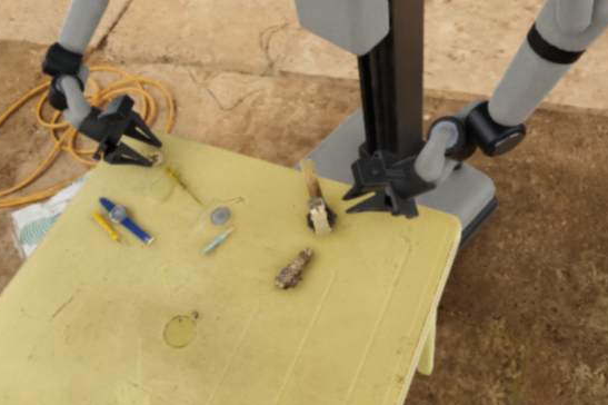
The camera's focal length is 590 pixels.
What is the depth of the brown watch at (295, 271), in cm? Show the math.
Actual size ≈ 8.0 cm
Edges: (279, 288), (314, 252)
Apparent size = √((314 − 279)² + (288 − 252)²) = 50 px
Depth = focal length × actual size ÷ apparent size = 590 × 8.0 ÷ 50 = 94.4 cm
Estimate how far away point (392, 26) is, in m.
1.14
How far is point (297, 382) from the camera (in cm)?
82.9
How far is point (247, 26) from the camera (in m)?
2.30
